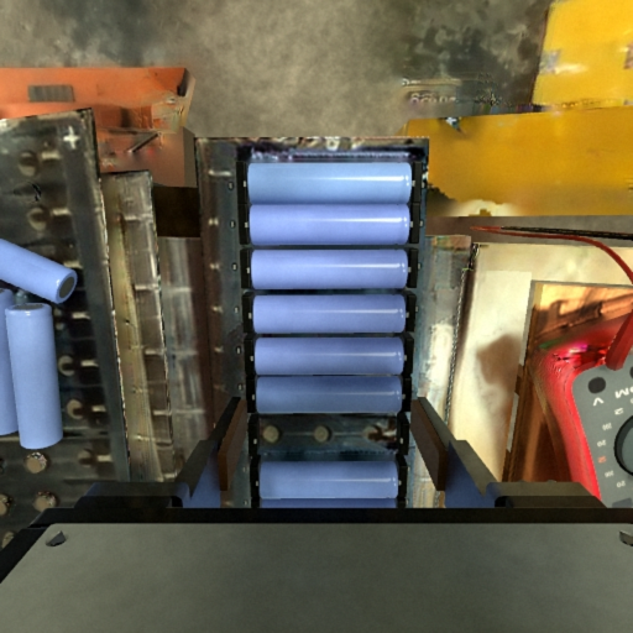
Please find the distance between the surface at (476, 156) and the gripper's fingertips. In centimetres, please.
42.7 cm

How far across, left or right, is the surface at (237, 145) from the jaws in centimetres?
left 4.0 cm

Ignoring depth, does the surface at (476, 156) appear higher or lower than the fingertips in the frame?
higher

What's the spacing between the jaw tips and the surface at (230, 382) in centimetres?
5.4 cm

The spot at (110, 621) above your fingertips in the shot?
no

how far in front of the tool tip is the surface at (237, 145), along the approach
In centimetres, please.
2.2 cm

